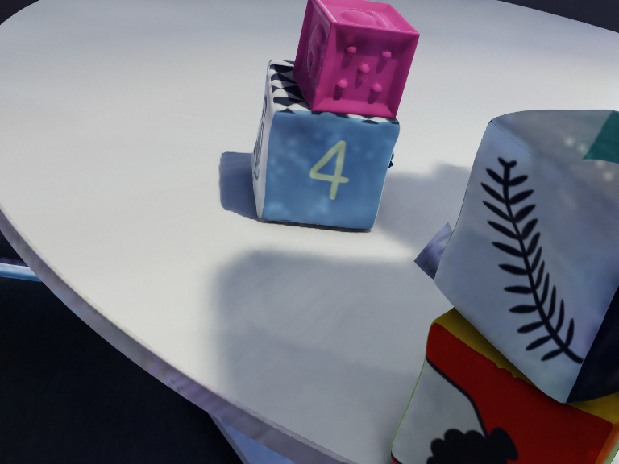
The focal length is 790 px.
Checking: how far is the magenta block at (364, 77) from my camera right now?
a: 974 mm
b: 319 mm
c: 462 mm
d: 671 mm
c: 462 mm

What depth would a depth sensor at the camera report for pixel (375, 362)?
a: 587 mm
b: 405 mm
b: 405 mm

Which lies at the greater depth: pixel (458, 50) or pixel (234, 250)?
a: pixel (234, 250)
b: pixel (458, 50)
b: pixel (458, 50)

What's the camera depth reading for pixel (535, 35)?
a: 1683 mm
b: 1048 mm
b: 1048 mm

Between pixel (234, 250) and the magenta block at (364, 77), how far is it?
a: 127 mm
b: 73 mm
a: 127 mm

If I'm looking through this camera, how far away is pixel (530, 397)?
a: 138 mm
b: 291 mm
b: 291 mm

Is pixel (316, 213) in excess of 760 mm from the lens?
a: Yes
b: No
b: No

